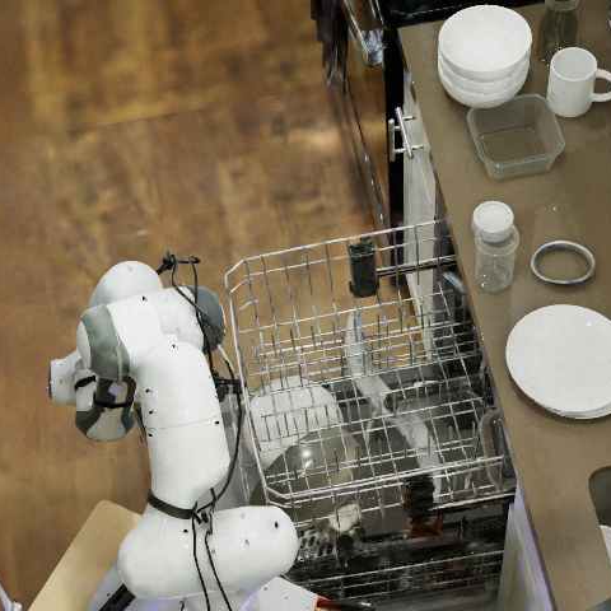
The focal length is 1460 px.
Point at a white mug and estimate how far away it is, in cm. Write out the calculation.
Pixel: (567, 65)
Opposite edges: (561, 50), (590, 105)
Span in the image = √((590 − 561)² + (105 − 50)²) = 62 px
True span ≈ 11.7 cm
Depth = focal length × true span / span in the image = 1460 × 11.7 / 62 = 275.5 cm
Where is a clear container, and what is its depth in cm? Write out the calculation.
Pixel: (497, 131)
Opposite edges: (476, 145), (559, 128)
Span in the image = √((559 − 476)² + (145 − 128)²) = 85 px
True span ≈ 14.9 cm
Depth = focal length × true span / span in the image = 1460 × 14.9 / 85 = 255.9 cm
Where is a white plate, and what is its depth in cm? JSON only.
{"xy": [579, 365], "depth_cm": 233.2}
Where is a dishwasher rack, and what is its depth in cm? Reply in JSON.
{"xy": [363, 371], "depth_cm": 280.1}
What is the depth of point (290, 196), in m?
3.773
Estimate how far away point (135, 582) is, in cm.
201.6
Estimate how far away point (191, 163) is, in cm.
387.1
